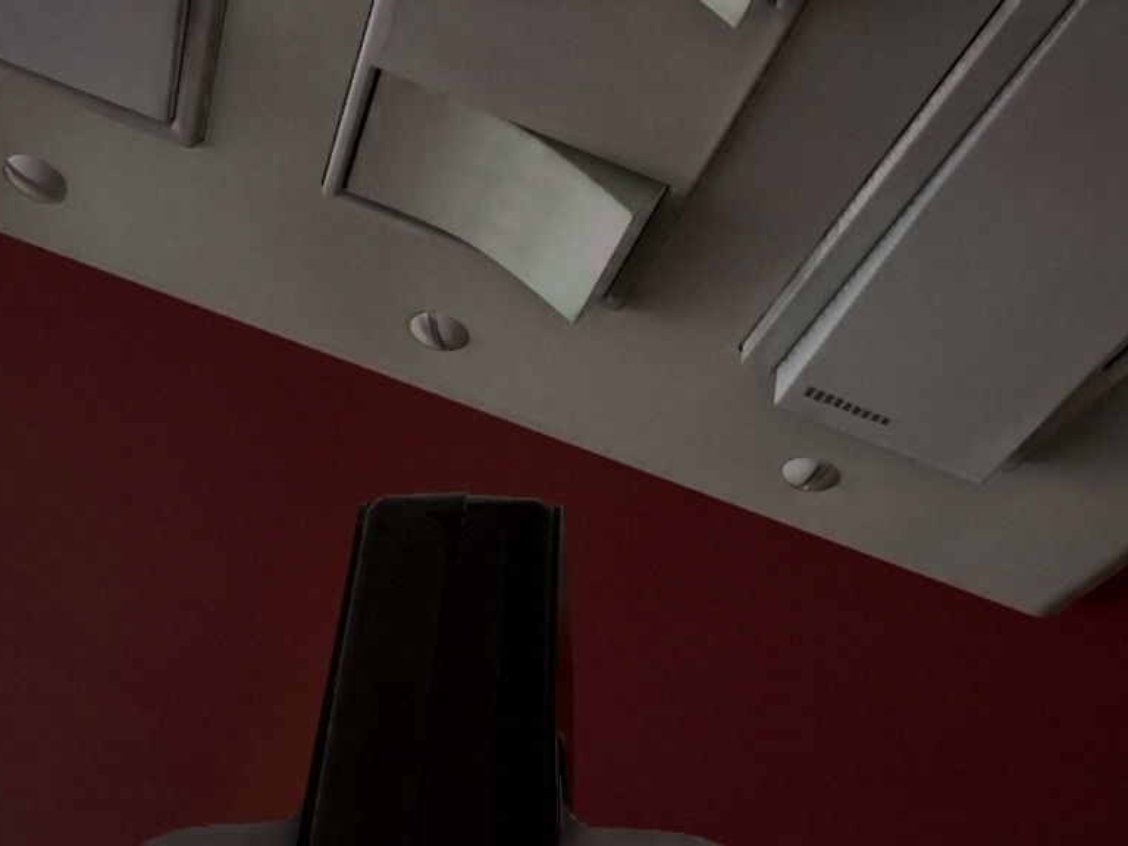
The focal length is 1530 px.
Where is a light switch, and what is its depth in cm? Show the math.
Position in the image: (533, 210)
Edge pixels: (358, 148), (626, 256)
Span in the image = sqrt((626 - 358)**2 + (256 - 148)**2) = 289 px
Real span ~ 2.8 cm
Depth = focal length * real span / span in the image = 1530 * 2.8 / 289 = 14.8 cm
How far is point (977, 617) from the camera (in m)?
0.207
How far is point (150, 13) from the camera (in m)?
0.136
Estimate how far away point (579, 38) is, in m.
0.129
